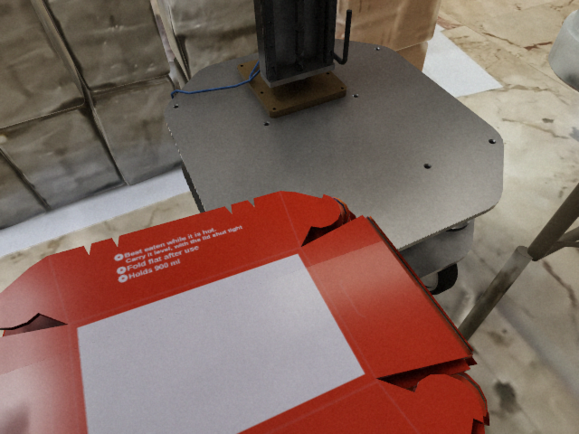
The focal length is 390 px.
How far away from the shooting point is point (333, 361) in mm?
255

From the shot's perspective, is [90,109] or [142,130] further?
[142,130]

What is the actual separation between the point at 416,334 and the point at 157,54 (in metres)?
0.983

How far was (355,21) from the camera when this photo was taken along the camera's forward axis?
3.428 feet

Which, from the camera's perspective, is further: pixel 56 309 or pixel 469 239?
pixel 469 239

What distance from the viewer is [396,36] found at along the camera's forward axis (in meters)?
1.141

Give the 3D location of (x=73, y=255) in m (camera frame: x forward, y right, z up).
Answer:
(0.302, -0.165, -0.029)

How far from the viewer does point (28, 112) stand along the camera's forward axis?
947mm

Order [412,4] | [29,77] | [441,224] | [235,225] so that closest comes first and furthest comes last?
[235,225]
[441,224]
[29,77]
[412,4]

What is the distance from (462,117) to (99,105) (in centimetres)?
85.9

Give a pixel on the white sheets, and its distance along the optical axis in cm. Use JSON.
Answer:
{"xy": [153, 189], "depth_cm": 121.1}

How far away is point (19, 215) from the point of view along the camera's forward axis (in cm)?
111.9

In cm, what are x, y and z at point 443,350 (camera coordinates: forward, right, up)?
(26.4, 10.4, -9.0)

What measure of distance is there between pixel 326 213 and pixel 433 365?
0.476ft

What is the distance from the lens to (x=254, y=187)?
639 millimetres

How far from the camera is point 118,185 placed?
121.8 centimetres

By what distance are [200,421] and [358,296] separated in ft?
0.438

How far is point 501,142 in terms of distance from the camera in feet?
2.271
